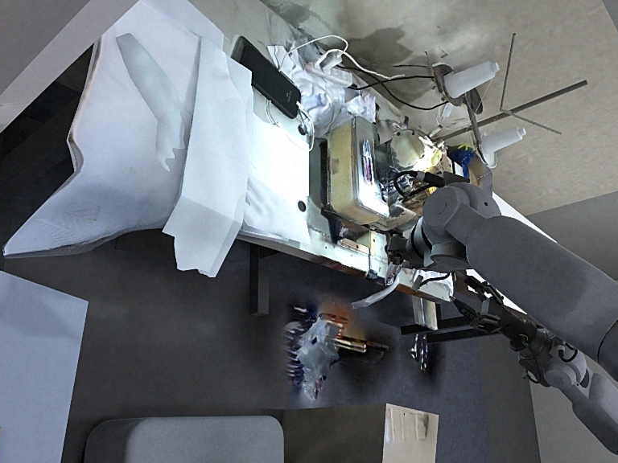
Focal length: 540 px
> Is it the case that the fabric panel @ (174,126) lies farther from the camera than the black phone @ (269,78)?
nope
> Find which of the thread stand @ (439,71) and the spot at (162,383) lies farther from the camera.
the spot at (162,383)
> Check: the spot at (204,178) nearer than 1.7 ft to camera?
nope
